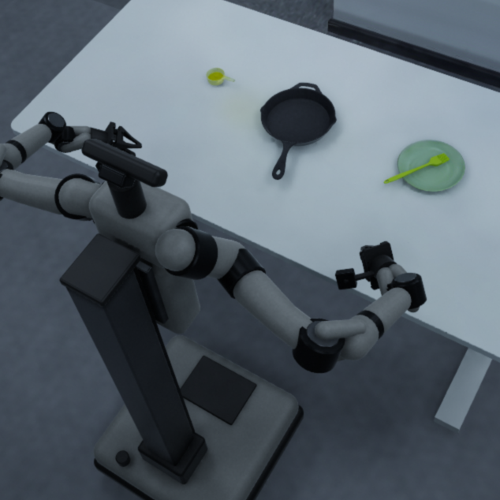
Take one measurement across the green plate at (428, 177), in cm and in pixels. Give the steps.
Actual span ≈ 18.2 cm
Edges: (397, 165), (465, 165)
Span in the image = 465 − 397 = 68 px
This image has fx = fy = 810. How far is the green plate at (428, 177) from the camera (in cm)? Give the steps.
Depth = focal length × actual span / span in the image = 810 × 18.2 / 68 = 216.8 cm
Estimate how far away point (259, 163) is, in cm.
233.4
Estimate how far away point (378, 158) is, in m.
2.30
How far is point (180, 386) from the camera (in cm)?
252.8
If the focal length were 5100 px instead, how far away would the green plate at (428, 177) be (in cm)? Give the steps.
Depth = focal length × actual span / span in the image = 5100 × 18.2 / 68 = 1365.0 cm
